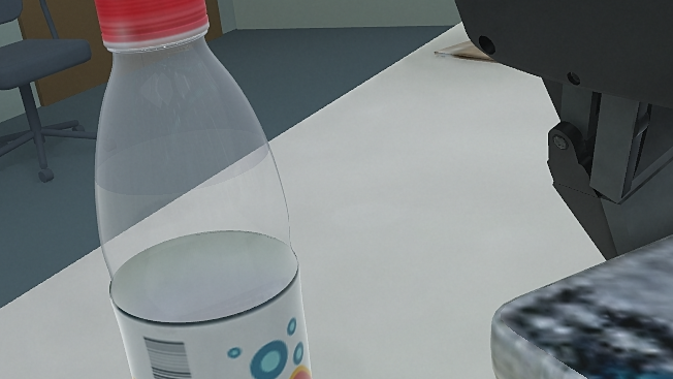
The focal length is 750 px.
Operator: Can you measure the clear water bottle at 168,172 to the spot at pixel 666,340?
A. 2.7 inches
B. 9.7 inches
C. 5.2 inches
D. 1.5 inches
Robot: C
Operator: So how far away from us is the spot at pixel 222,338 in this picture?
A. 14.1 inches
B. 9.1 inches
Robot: B
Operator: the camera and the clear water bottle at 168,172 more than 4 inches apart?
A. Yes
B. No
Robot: A
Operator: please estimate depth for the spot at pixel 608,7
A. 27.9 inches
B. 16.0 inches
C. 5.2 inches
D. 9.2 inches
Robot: C
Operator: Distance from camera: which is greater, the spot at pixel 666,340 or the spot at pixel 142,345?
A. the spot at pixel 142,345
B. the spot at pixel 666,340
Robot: A
